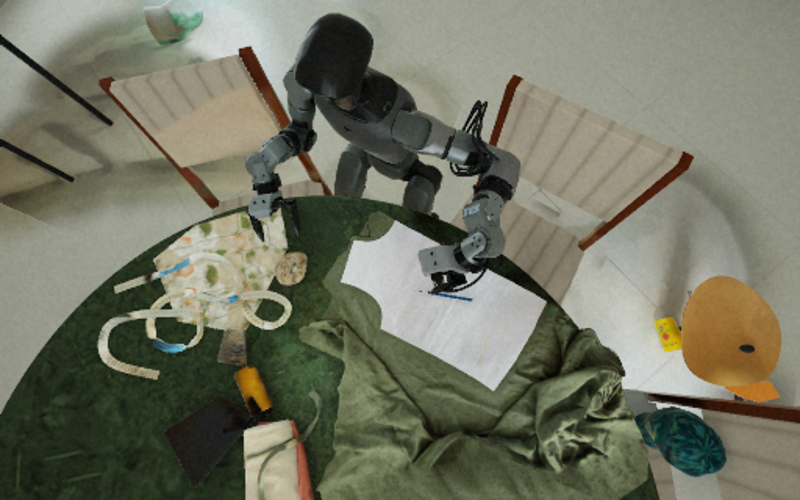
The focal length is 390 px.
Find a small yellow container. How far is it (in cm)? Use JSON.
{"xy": [671, 342], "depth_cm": 155.5}
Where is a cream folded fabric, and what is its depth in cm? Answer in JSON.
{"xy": [278, 432], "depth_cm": 85.5}
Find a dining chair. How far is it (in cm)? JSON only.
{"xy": [207, 117], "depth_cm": 110.0}
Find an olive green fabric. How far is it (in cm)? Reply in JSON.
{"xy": [580, 421], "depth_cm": 82.8}
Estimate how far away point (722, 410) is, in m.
0.892
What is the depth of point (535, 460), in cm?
83.4
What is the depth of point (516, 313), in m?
0.929
